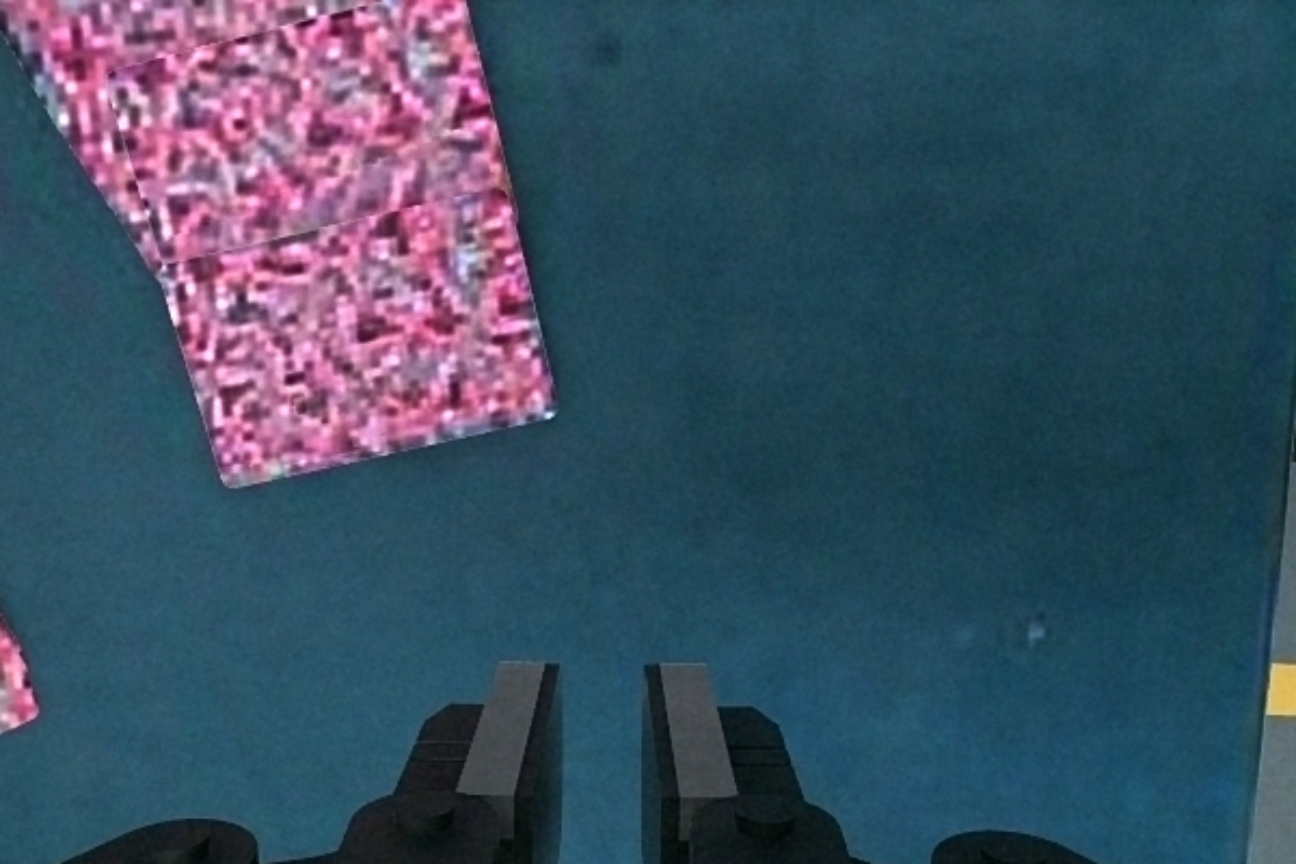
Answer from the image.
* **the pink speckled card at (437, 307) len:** 9 centimeters
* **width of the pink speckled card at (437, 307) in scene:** 6 centimeters
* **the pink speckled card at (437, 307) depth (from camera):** 34 centimeters
